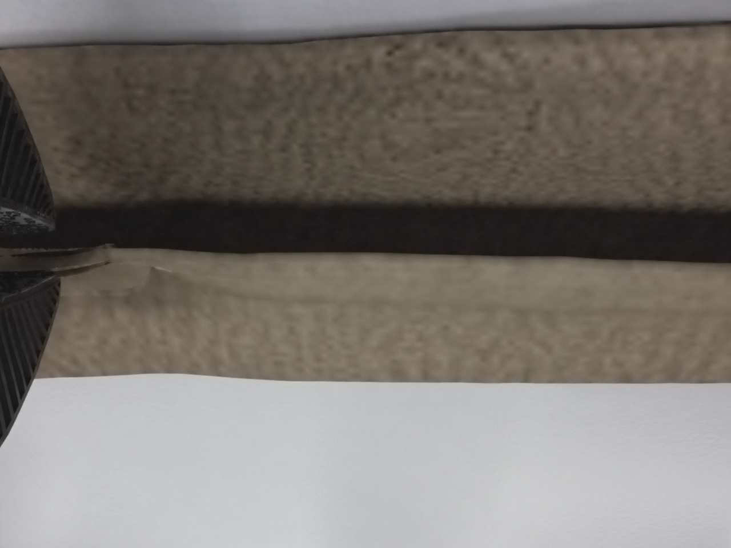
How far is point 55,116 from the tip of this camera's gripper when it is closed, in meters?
0.03

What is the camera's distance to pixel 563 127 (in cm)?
19.7

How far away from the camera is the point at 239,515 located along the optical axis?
0.41 m

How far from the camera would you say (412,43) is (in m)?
0.19

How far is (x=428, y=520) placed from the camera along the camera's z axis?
0.41m

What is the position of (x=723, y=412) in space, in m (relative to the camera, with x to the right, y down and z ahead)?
(0.132, 0.051, 0.317)

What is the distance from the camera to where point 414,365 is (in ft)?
0.68

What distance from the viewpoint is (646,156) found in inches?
7.94

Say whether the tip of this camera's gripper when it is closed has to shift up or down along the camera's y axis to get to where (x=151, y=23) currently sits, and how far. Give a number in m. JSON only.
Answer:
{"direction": "up", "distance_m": 0.052}

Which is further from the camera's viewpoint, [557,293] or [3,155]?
[557,293]

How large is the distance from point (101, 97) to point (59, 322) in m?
0.06

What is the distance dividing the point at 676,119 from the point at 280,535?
1.018 ft

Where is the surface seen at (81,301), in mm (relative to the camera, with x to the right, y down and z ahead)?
(-69, 7, 209)

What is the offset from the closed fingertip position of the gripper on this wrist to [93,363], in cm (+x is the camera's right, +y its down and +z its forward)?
(0.8, 2.8, 1.9)

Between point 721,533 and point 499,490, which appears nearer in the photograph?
point 499,490

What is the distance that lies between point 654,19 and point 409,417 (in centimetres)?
18.7

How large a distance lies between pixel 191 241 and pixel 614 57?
122 millimetres

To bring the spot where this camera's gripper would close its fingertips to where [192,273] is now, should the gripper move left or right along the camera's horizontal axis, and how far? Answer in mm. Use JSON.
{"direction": "right", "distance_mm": 37}

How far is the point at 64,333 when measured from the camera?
8.37 inches

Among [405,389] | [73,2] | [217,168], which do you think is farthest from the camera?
[405,389]

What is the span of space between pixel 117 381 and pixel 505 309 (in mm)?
178

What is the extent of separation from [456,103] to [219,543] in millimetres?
319

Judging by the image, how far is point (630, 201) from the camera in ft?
0.71

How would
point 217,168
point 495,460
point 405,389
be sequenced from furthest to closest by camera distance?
point 495,460 > point 405,389 > point 217,168

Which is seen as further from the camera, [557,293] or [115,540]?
[115,540]

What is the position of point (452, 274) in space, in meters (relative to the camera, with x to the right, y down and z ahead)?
(0.019, 0.000, 0.193)

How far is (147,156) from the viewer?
0.692ft
